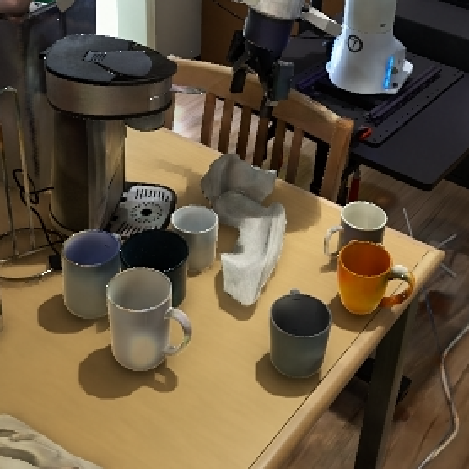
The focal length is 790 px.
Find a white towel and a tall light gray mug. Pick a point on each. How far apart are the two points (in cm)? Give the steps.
White towel: pixel (240, 177), depth ~ 146.8 cm
Tall light gray mug: pixel (129, 304), depth ~ 115.5 cm
Difference across the image ~ 21.9 cm
Depth difference = 146.8 - 115.5 = 31.3 cm
Straight-line distance = sqrt(difference across the image**2 + depth difference**2) = sqrt(21.9**2 + 31.3**2) = 38.2 cm
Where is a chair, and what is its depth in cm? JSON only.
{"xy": [306, 120], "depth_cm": 163.5}
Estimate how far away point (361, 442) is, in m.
1.67
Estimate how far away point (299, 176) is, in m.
2.94
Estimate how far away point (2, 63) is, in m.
1.31
